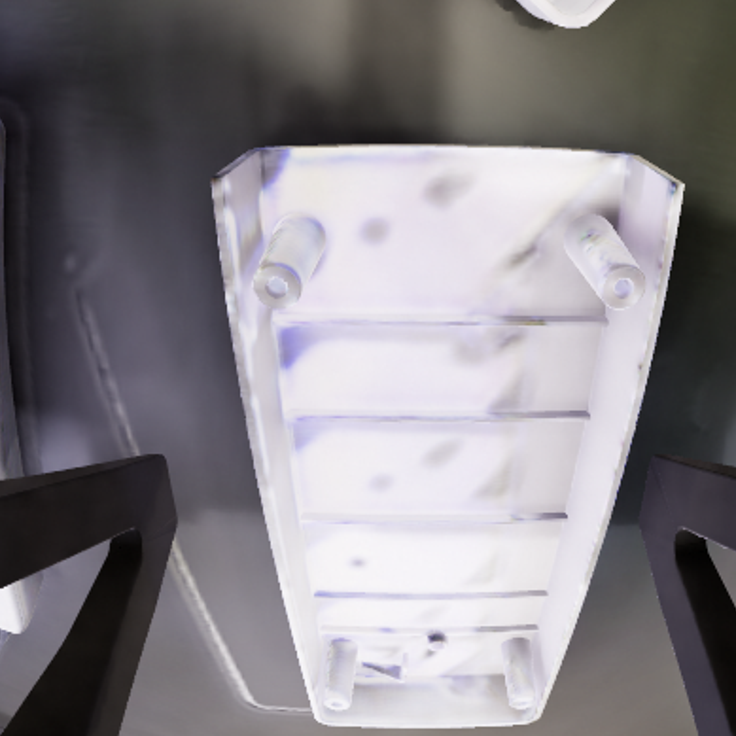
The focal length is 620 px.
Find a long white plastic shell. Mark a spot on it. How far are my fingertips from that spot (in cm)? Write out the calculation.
Where the fingertips would meet: pixel (408, 496), depth ≈ 9.8 cm
Long white plastic shell: pixel (388, 284), depth ≈ 9.7 cm
Ahead = object depth - fingertip depth = 9.7 - 9.8 = -0.1 cm
Right of the fingertips ≈ -0.3 cm
Down from the fingertips ≈ -3.4 cm
Total distance = √(ahead² + right² + down²) = √((-0.1)² + (-0.3)² + (-3.4)²) = 3.4 cm
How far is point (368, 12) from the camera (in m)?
0.079
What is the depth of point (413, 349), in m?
0.103
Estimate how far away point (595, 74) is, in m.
0.083
